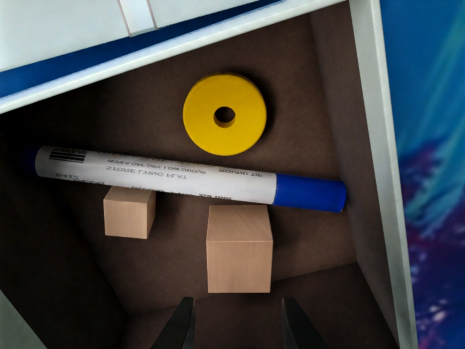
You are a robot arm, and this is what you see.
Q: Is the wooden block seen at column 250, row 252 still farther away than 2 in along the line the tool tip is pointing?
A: No
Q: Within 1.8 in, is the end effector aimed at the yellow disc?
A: No
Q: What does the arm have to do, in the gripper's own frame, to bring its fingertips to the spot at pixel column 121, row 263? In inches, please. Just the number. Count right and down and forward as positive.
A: -2.5, +1.2, +2.2
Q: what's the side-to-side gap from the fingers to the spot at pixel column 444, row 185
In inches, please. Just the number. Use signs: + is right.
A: +4.1
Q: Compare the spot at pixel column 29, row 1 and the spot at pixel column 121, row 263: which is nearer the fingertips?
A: spot at pixel column 121, row 263
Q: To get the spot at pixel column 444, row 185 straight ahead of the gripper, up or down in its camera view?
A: up
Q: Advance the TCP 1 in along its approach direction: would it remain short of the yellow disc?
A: Yes
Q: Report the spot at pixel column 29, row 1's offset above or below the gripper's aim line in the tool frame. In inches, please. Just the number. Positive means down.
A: -4.0
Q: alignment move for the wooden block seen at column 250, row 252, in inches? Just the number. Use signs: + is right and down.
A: +0.2, -0.1
